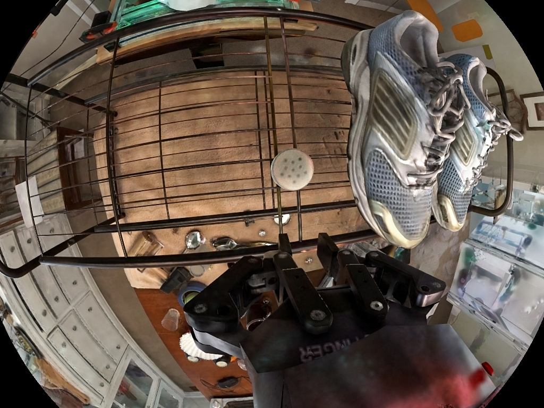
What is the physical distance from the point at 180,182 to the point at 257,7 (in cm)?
42.7

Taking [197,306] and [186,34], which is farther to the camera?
[186,34]

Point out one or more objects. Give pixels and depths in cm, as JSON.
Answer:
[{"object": "drawer", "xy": [75, 282], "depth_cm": 96.4}, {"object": "dark wire rack", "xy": [238, 254], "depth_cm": 20.6}]

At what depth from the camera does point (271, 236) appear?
1.792 ft

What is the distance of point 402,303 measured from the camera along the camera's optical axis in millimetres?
94

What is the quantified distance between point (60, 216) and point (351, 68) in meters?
2.013

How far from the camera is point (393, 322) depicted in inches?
2.49

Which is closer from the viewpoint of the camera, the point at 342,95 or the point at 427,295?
the point at 427,295

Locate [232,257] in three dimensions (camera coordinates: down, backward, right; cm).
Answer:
(5.6, -20.5, -4.1)

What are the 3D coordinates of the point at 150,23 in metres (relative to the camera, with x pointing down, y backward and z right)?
(-0.211, -0.139, -0.142)

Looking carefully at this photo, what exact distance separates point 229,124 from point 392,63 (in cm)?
41.4

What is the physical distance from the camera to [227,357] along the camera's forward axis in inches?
22.31

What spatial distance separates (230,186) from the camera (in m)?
0.504

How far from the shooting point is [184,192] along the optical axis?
1.598 ft

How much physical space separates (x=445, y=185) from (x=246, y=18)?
21.02 inches

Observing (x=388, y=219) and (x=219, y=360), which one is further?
(x=219, y=360)

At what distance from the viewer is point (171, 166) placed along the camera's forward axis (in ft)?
1.540

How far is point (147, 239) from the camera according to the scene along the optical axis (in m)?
0.455
